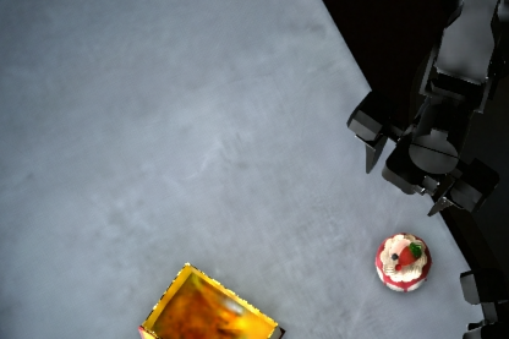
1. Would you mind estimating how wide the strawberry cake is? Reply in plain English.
Measured across, the strawberry cake comes to 0.07 m.
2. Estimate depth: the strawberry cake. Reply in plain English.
The distance from the camera to the strawberry cake is 2.92 m.
